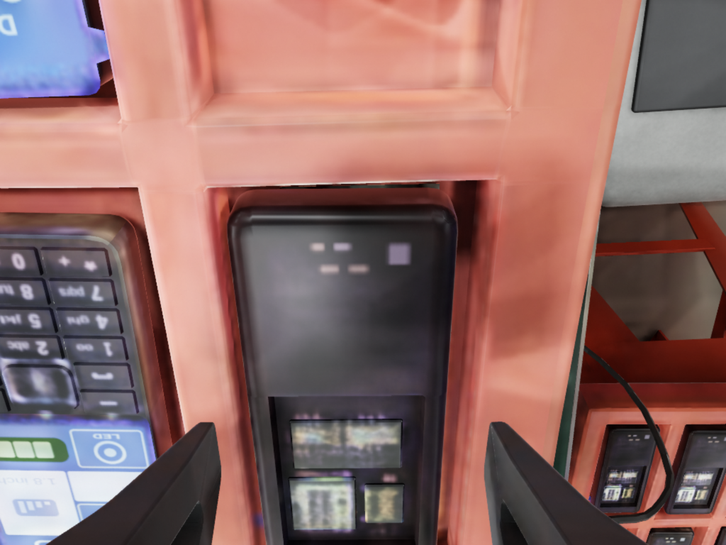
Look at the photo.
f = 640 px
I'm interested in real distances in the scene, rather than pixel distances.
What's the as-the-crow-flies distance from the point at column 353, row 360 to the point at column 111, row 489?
2.8 in
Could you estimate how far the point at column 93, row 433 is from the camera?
5.9 in
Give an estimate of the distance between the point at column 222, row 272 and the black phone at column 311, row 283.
0.8 in
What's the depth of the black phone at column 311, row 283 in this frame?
5.2 in
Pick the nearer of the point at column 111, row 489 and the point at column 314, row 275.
The point at column 314, row 275
